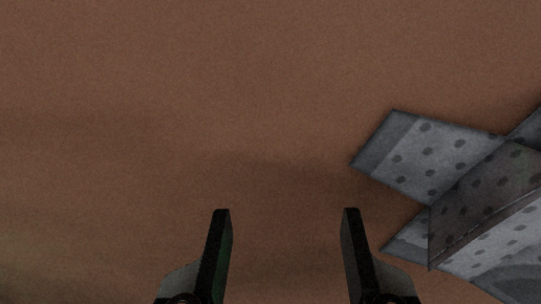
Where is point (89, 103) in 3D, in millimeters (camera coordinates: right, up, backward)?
(-138, 38, -243)

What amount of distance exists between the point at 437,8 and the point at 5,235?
1.504ft

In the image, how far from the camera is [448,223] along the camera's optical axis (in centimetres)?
24.5

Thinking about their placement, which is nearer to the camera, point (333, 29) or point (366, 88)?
point (333, 29)

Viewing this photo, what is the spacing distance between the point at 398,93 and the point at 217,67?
13.5 centimetres

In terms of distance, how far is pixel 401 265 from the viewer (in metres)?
0.360

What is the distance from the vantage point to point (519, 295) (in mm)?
255

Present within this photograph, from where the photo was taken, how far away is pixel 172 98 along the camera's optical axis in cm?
23.6

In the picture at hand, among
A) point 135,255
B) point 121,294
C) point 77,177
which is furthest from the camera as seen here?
point 121,294

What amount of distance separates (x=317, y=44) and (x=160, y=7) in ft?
0.339

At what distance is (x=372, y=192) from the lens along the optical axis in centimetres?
28.8

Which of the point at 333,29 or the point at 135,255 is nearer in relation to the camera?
the point at 333,29

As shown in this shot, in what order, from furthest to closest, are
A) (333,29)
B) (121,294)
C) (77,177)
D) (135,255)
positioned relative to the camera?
1. (121,294)
2. (135,255)
3. (77,177)
4. (333,29)

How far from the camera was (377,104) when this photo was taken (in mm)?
231

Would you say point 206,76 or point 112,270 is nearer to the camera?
point 206,76

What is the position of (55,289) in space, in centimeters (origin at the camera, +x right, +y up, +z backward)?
(-27.5, -17.7, -41.6)

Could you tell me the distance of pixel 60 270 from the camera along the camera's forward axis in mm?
388

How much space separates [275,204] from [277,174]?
4.0 cm

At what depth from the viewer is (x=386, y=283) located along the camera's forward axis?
4.11 inches

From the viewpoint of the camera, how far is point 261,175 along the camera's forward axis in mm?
281

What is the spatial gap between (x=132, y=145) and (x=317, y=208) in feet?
0.584

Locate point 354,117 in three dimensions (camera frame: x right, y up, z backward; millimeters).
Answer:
(67, 27, -240)

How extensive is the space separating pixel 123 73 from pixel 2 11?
0.252 ft
